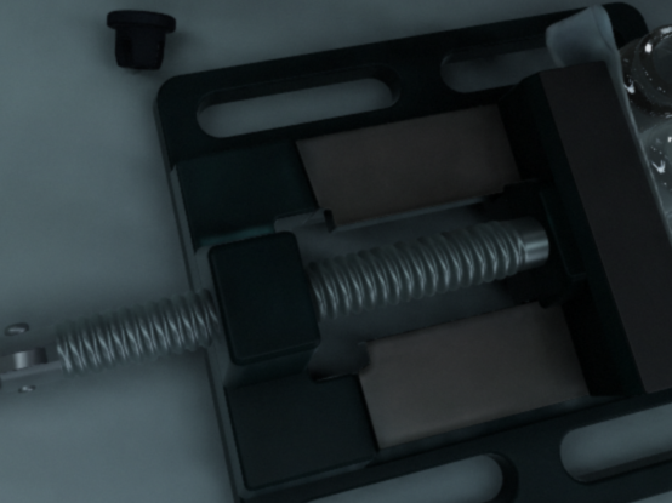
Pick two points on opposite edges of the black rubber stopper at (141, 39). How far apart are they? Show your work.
True span: about 1.5 cm
Edge pixels: (141, 10), (141, 68)
Span in pixels = 68 - 10 = 58 px
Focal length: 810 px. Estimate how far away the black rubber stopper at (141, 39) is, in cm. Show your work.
Depth = focal length * true span / span in pixels = 810 * 1.5 / 58 = 20.9 cm
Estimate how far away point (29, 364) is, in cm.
16.8
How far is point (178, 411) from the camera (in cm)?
20.5
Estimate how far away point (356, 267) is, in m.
0.182
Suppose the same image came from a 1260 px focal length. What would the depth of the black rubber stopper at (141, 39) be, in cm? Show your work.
Depth = focal length * true span / span in pixels = 1260 * 1.5 / 58 = 32.6 cm
